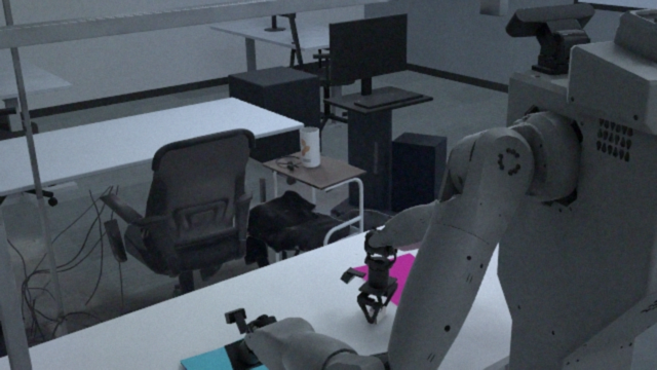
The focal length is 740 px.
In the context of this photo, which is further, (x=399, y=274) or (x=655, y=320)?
(x=399, y=274)

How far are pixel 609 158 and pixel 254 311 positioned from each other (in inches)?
46.50

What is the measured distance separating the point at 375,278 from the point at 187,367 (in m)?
0.525

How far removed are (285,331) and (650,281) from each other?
0.665m

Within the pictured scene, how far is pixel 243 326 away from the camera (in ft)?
5.514

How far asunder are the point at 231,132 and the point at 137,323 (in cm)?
106.0

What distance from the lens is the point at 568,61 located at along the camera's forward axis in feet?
4.399

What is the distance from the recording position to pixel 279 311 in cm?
207.4

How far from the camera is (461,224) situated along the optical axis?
1.180m

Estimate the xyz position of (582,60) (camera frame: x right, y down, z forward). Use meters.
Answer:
(0.386, -0.190, 1.131)

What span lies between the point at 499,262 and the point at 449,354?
0.441m

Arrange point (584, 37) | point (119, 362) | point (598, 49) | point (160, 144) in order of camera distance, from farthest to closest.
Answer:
point (160, 144)
point (119, 362)
point (584, 37)
point (598, 49)

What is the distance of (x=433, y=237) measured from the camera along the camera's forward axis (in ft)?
3.918

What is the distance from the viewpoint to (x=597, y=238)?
4.029 ft

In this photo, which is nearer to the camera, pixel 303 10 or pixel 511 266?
pixel 303 10

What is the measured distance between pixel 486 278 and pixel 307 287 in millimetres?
536

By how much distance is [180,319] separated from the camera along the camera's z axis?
2051mm

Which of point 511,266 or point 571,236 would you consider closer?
point 571,236

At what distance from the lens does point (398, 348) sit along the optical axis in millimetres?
1151

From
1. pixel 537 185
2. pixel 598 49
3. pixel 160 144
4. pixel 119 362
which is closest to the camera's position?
pixel 598 49

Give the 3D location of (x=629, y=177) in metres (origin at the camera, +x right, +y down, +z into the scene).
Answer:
(0.461, -0.012, 1.140)

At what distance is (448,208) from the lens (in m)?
1.200

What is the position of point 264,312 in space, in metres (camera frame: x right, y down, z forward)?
(-0.179, 0.356, 2.071)
